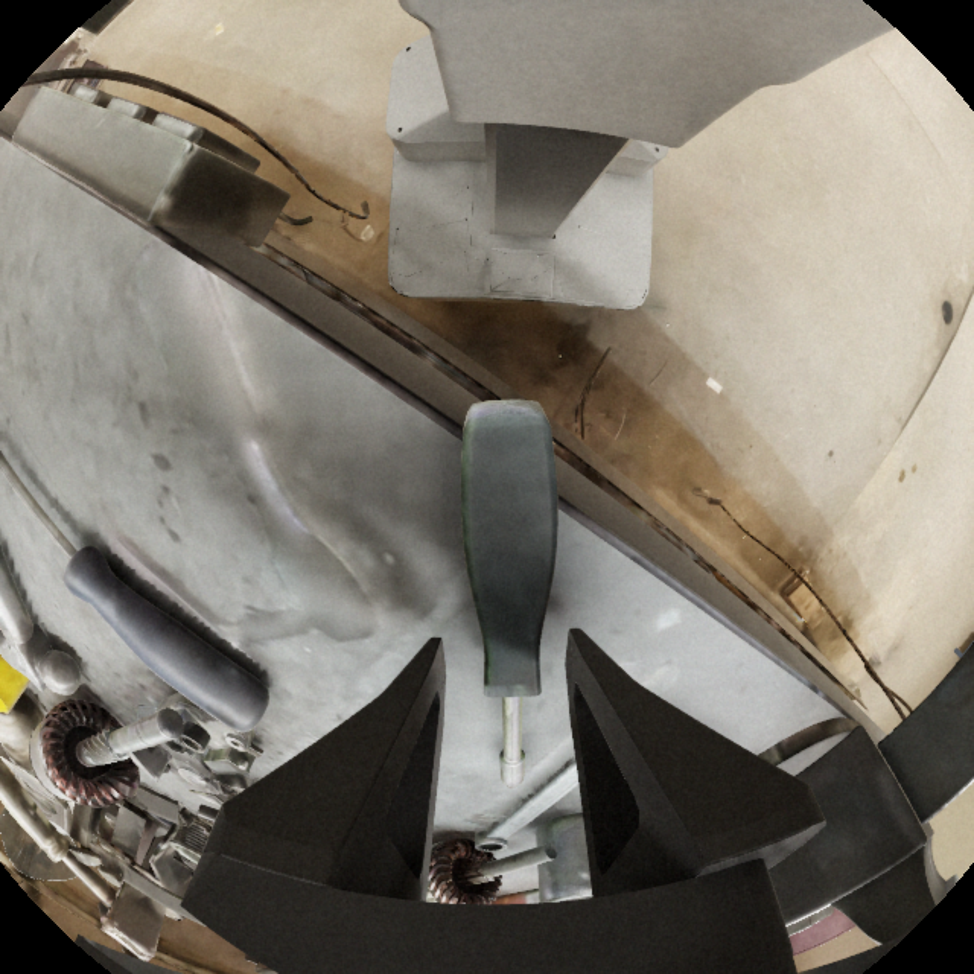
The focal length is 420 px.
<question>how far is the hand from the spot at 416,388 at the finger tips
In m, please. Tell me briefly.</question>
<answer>0.073 m, roughly.</answer>
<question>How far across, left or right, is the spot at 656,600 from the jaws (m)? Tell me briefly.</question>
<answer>Just about 0.046 m right.</answer>
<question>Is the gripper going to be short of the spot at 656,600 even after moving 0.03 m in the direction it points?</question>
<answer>No.</answer>
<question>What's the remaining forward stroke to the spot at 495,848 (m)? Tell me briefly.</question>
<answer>The spot at 495,848: 0.006 m.</answer>
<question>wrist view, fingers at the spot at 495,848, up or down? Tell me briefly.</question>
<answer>Down.</answer>
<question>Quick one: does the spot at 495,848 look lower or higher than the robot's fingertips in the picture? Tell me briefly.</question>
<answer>In the picture, the spot at 495,848 appears lower than the robot's fingertips.</answer>
